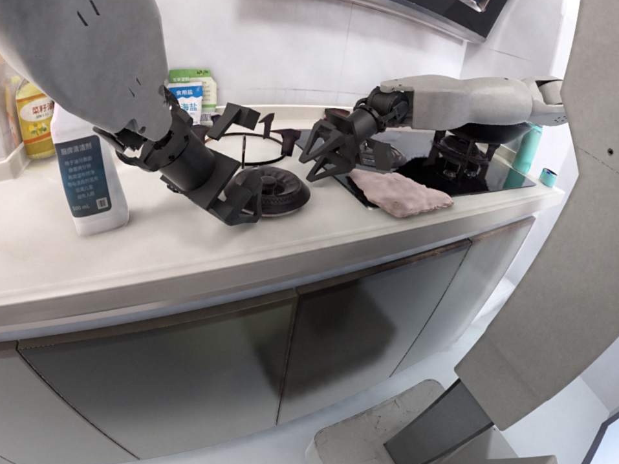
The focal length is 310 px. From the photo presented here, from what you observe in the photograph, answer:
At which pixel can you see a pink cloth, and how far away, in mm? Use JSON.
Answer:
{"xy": [389, 187], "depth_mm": 517}

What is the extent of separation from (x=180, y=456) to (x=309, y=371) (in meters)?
0.64

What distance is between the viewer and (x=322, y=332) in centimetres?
58.3

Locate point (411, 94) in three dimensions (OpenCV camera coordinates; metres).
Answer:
(0.210, -0.283, 0.563)

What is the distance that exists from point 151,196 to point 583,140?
1.971 feet

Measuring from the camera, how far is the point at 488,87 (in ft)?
1.59

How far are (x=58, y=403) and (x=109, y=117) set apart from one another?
1.834ft

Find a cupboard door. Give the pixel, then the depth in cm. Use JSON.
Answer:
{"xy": [337, 335], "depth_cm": 61.9}

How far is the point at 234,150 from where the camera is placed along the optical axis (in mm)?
641

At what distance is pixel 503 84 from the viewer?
48.2 cm

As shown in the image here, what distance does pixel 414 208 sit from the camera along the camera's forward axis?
487mm

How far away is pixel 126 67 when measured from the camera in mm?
155

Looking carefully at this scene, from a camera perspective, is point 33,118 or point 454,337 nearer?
point 33,118

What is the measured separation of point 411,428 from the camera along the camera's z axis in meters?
0.62

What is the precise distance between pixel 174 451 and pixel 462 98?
1160 mm

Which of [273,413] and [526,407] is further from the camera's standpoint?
[273,413]

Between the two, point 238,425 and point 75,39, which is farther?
point 238,425

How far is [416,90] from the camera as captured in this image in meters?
0.49

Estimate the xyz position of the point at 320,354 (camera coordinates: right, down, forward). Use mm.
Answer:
(25, 271, 642)

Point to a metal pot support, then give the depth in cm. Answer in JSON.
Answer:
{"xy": [294, 134], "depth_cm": 61.7}
